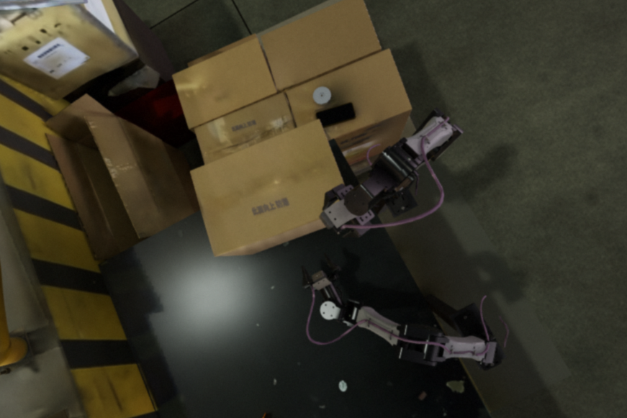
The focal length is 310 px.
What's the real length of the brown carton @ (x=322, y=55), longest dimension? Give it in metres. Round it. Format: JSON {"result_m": 0.5}
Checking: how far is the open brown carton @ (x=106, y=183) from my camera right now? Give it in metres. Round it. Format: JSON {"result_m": 1.7}
